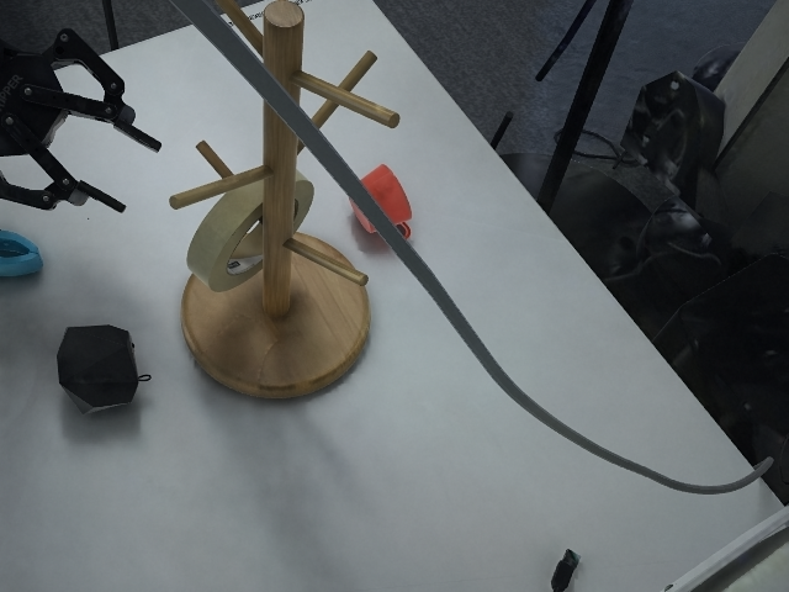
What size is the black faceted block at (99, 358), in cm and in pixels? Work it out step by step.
Real size ≈ 6.7 cm
Edge pixels: (91, 325), (112, 406)
Apparent size = √((112 − 91)² + (406 − 325)²) = 84 px
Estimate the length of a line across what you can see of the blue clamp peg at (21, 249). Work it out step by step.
Real size ≈ 3.4 cm
Edge pixels: (21, 235), (21, 275)
Apparent size = 275 − 235 = 40 px
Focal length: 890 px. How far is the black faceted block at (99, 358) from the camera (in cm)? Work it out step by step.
Distance from the camera = focal length × real size / apparent size = 890 × 6.7 / 84 = 71.0 cm
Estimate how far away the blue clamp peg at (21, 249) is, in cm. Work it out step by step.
Distance from the camera = focal length × real size / apparent size = 890 × 3.4 / 40 = 75.7 cm
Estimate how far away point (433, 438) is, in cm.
75.6
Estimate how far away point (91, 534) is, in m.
0.682
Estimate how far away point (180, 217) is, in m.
0.832
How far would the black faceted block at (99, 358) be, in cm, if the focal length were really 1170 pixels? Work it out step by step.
Distance from the camera = focal length × real size / apparent size = 1170 × 6.7 / 84 = 93.3 cm
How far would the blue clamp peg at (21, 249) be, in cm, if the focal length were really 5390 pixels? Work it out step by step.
Distance from the camera = focal length × real size / apparent size = 5390 × 3.4 / 40 = 458.1 cm
